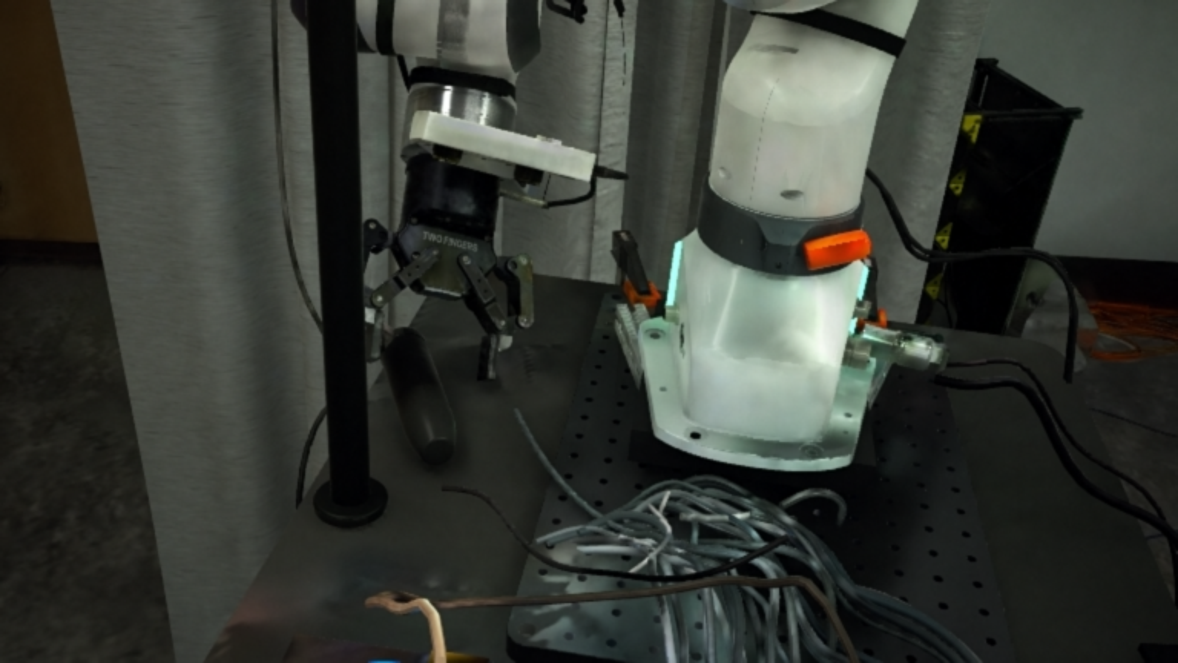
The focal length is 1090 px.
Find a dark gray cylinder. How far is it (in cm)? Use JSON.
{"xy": [433, 448], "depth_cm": 78.5}
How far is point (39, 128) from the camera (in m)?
2.349
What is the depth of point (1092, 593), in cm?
73.5
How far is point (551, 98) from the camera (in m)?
1.278
